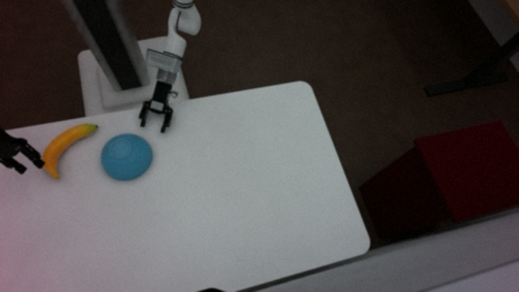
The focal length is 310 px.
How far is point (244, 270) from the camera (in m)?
0.822
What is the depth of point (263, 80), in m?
1.988
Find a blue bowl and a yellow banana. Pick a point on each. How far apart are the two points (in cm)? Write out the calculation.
Blue bowl: pixel (119, 149), depth ≈ 85.6 cm
Yellow banana: pixel (67, 138), depth ≈ 88.4 cm
Difference across the image ≈ 16.6 cm
Depth difference = 88.4 − 85.6 = 2.8 cm
Distance = √(difference across the image² + depth difference²) = √(16.6² + 2.8²) = 16.8 cm
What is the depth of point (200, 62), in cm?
199.8
